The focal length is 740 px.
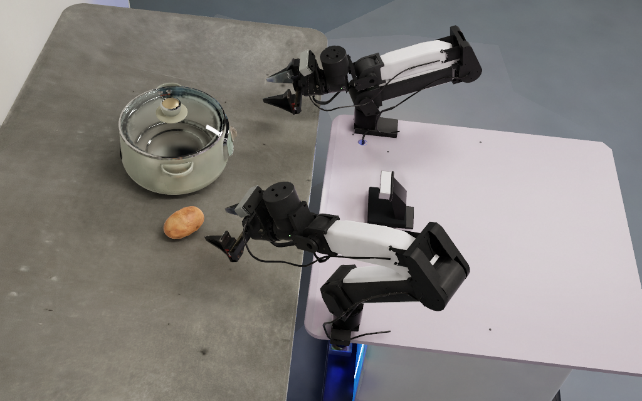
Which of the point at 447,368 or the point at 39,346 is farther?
the point at 447,368

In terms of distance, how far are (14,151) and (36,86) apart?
0.24 meters

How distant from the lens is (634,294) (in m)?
1.61

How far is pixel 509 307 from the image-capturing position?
5.145 feet

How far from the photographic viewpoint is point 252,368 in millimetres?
1435

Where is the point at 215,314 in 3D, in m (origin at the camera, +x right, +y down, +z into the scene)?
(-0.214, 0.232, 1.509)

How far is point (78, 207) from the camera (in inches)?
65.56

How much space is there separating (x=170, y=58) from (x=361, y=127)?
577 millimetres

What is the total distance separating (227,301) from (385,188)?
1.368 feet

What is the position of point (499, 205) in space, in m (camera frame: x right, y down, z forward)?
(0.424, 0.013, 1.756)

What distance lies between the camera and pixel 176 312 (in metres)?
1.50

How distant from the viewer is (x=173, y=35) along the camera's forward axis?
2102 millimetres

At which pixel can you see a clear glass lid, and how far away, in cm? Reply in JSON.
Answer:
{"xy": [170, 130], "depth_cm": 162.2}

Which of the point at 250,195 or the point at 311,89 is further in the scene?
the point at 311,89

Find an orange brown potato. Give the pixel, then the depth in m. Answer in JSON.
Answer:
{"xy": [181, 218], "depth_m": 1.593}

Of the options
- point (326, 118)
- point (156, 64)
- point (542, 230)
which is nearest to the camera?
point (542, 230)

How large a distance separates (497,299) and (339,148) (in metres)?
0.55

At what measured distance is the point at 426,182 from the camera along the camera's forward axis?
1794 millimetres

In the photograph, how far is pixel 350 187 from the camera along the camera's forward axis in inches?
69.75

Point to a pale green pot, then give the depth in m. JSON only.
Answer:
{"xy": [145, 168], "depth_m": 1.632}
